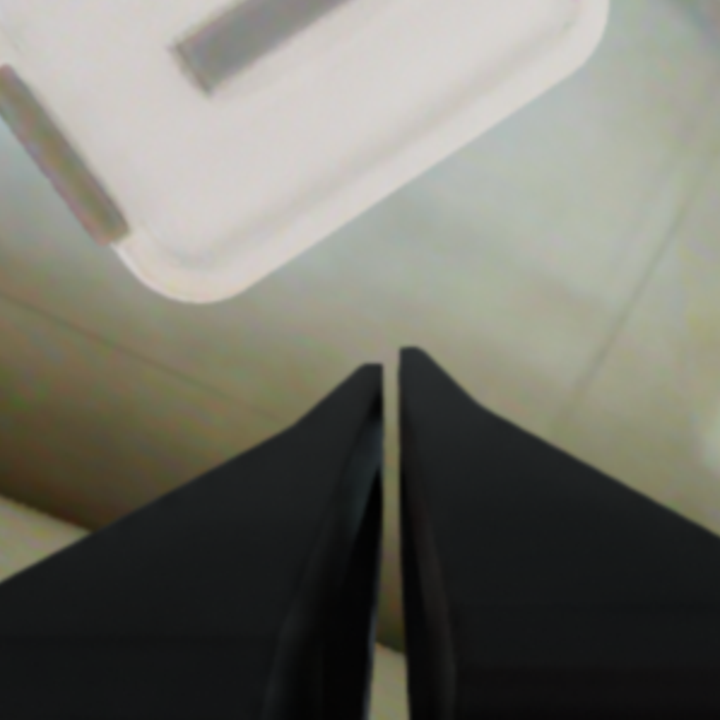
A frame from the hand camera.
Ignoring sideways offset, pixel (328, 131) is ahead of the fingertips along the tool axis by 12.2 inches.
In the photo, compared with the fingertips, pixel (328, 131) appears higher.
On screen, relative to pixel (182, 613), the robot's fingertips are higher.
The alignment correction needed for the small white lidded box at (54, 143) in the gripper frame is 6.3 inches to the left and 2.1 inches down.
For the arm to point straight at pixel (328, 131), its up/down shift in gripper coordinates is 2.2 inches down.
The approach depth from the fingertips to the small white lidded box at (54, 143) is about 11.1 inches.
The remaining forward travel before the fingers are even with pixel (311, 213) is 11.6 inches.
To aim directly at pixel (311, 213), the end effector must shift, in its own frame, down.
